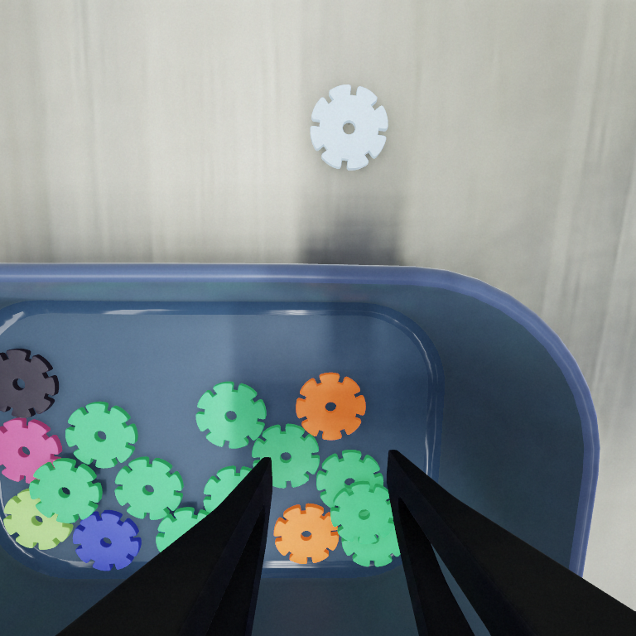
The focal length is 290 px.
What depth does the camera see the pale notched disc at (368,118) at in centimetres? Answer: 12.0
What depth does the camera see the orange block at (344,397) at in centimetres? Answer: 13.4
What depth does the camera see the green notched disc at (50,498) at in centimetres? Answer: 13.7
